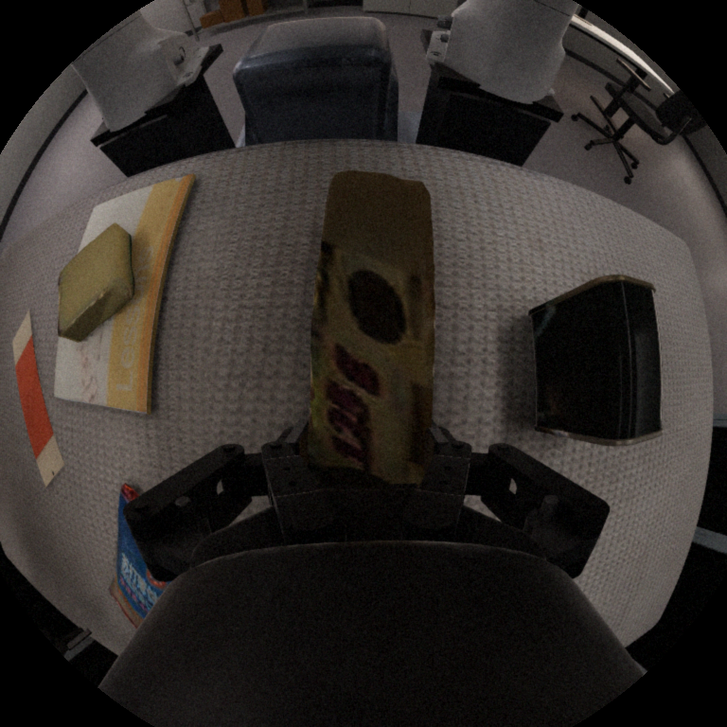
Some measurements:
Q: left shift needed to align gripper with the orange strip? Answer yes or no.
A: yes
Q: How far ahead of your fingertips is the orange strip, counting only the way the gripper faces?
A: About 0.015 metres.
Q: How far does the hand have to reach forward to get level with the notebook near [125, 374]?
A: About 0.023 metres, forward only.
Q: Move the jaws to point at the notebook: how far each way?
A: 0.186 metres to the left and 0.029 metres up in the gripper frame.
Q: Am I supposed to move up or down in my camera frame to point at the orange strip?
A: I'd say down.
